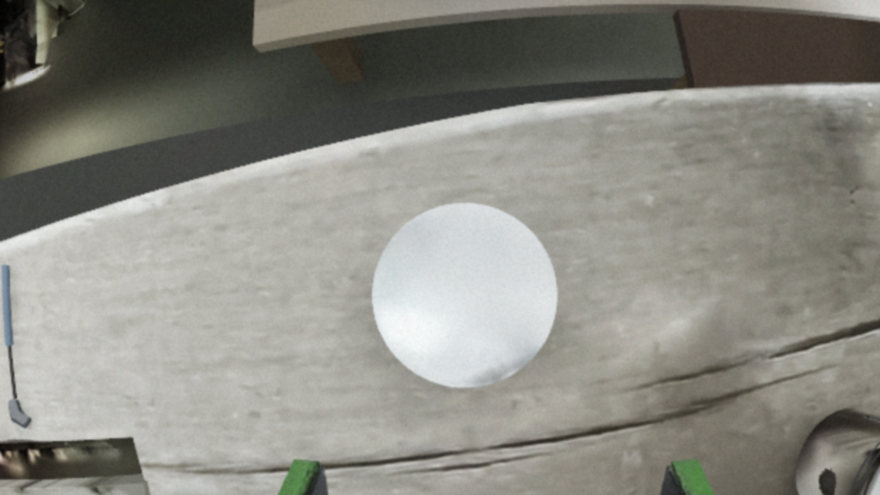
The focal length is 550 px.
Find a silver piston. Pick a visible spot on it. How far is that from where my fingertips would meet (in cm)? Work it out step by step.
Where the fingertips would meet: pixel (494, 466), depth ≈ 14.4 cm
Silver piston: pixel (447, 304), depth ≈ 19.6 cm
Ahead = object depth − fingertip depth = 19.6 − 14.4 = 5.2 cm
Right of the fingertips ≈ -1.6 cm
Down from the fingertips ≈ -4.0 cm
Distance = √(ahead² + right² + down²) = √(5.2² + (-1.6)² + (-4.0)²) = 6.8 cm
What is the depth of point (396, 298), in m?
0.20
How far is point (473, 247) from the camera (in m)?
0.20
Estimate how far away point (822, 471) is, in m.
0.25
